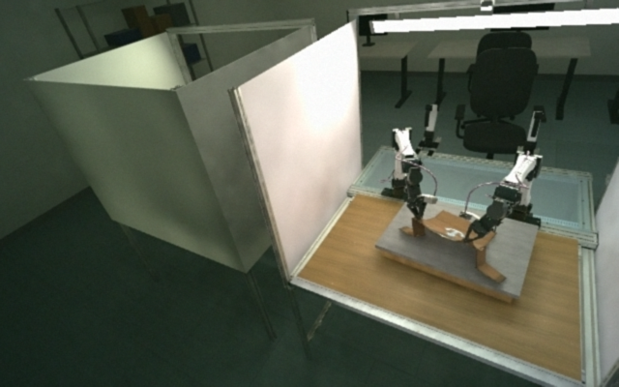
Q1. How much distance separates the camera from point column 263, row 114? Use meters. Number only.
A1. 1.29

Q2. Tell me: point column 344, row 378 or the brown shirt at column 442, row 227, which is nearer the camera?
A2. brown shirt at column 442, row 227

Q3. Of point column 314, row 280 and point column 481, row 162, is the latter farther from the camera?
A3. yes

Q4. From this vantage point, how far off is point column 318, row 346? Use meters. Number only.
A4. 2.14

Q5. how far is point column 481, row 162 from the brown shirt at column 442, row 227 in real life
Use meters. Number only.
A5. 0.84

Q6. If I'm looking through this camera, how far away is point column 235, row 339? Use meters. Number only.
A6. 2.27

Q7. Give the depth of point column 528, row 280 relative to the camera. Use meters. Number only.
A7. 1.44

